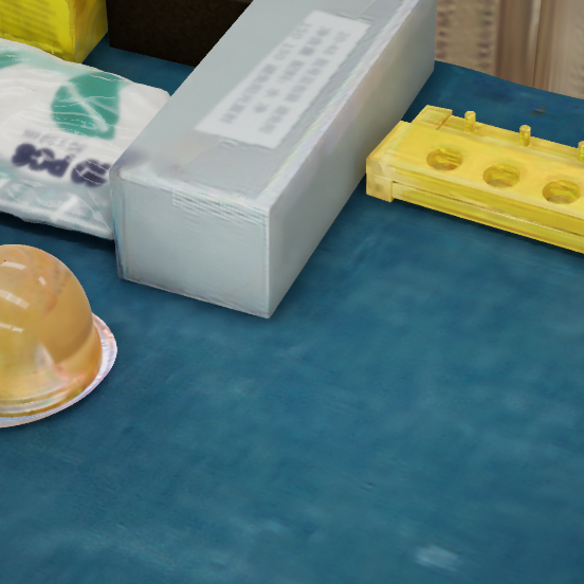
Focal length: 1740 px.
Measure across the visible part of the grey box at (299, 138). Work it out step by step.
Actual size ≈ 10.3 cm
Edge pixels: (194, 69), (360, 179)
Size in pixels = sqrt((360 - 194)^2 + (179 - 69)^2) = 199 px
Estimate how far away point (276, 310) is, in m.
0.83
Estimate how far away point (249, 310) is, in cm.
82.4
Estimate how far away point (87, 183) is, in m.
0.87
